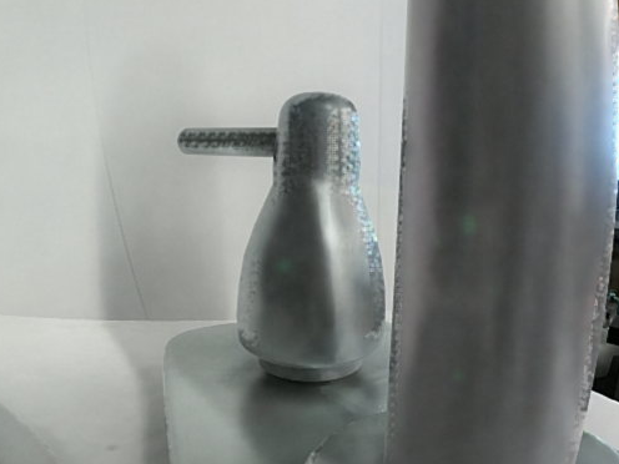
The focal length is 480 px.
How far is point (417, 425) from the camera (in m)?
0.036
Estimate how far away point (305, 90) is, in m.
0.159
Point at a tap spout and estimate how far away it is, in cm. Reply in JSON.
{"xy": [517, 263], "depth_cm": 3.2}
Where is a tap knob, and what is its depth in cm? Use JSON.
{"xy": [333, 267], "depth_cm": 7.5}
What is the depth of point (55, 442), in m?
0.064
